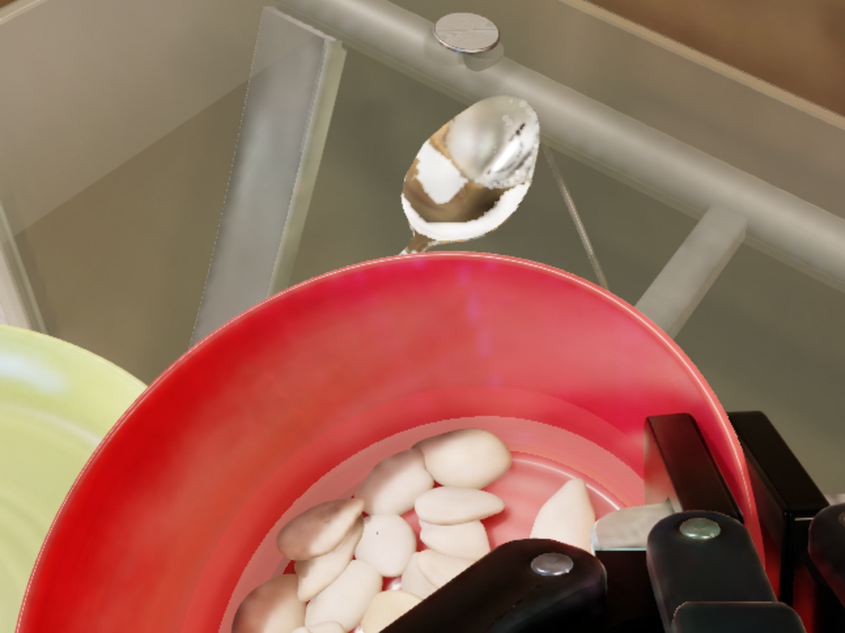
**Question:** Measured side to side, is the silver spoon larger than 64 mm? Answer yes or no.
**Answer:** No.

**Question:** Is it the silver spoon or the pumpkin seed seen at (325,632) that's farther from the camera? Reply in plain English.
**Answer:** The silver spoon is the more distant one.

